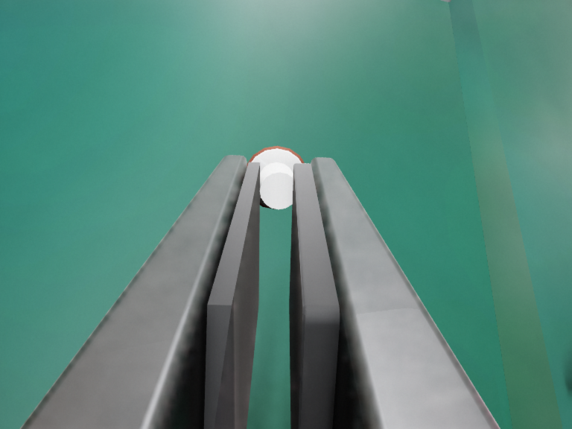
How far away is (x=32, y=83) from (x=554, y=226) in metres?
0.32

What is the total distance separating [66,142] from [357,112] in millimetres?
179

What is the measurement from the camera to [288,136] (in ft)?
1.02

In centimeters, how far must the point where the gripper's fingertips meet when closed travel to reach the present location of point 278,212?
17.8

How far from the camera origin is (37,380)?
19.7cm

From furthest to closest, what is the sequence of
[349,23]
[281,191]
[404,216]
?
[349,23] > [404,216] > [281,191]

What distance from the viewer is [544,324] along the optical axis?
0.849ft

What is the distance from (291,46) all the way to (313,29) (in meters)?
0.03

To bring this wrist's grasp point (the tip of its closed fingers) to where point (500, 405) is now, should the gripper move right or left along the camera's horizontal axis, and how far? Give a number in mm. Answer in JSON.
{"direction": "right", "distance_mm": 97}

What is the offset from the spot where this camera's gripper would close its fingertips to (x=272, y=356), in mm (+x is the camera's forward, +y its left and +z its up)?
(127, 4, -57)

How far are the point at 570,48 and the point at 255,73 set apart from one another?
298 mm

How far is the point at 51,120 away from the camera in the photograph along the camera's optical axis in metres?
0.28

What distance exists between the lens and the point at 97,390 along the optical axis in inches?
1.18

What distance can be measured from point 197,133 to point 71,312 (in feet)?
0.41

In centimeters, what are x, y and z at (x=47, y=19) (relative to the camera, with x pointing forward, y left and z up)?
(33.8, 15.8, 12.9)

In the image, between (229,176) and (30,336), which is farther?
(30,336)

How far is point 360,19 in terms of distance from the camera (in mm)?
415

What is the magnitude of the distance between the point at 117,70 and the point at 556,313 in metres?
0.29

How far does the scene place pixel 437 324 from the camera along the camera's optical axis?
9.71 inches

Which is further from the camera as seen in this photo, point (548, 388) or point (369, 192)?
point (369, 192)

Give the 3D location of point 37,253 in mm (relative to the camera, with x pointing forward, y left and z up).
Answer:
(231, 112, -18)

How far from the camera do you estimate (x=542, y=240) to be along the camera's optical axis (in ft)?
0.97

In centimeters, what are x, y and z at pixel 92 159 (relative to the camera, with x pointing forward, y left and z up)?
(27.1, 10.3, 2.9)

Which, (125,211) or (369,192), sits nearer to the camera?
(125,211)

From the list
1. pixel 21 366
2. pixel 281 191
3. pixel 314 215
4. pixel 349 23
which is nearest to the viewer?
pixel 314 215

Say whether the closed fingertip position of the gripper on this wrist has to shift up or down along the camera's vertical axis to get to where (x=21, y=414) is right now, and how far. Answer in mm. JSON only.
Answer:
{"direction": "down", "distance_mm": 70}

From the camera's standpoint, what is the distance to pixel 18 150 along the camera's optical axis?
265mm
